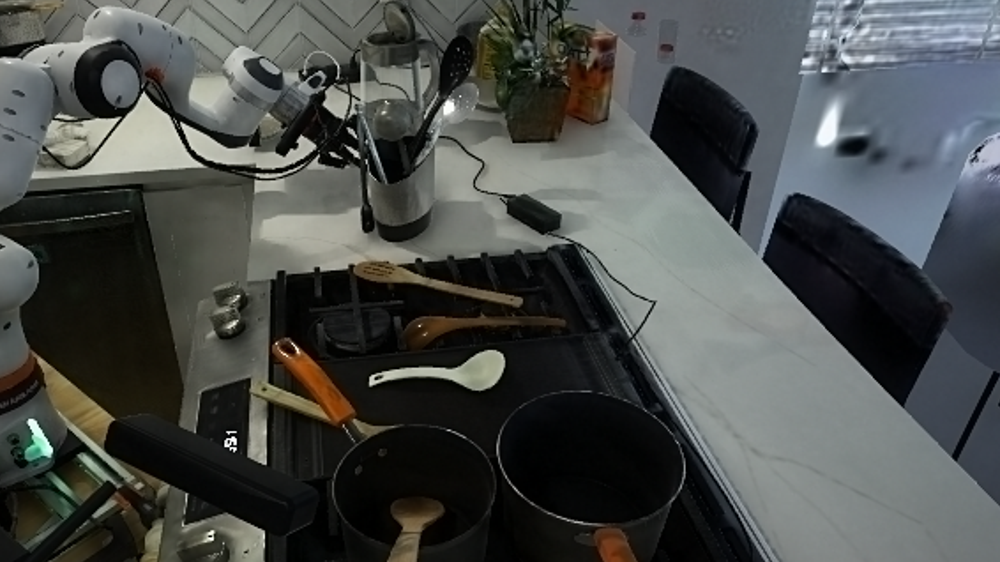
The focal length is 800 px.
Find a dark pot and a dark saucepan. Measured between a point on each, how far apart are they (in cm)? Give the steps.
Dark pot: at (557, 456), depth ≈ 95.0 cm
Dark saucepan: at (451, 546), depth ≈ 76.8 cm
Offset across the image ≈ 14.1 cm
Depth offset = 95.0 − 76.8 = 18.2 cm
Straight-line distance = √(offset across the image² + depth offset²) = √(14.1² + 18.2²) = 23.0 cm
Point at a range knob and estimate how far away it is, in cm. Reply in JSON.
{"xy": [196, 550], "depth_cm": 89.5}
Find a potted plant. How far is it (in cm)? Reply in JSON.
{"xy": [546, 99], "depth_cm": 182.1}
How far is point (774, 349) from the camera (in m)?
1.222
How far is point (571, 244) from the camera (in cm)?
143.6
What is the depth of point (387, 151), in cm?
157.1
